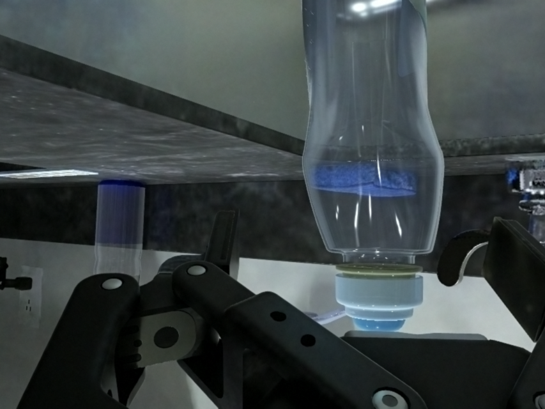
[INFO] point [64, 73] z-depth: 21.4 cm
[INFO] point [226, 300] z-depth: 10.3 cm
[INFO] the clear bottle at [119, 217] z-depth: 65.5 cm
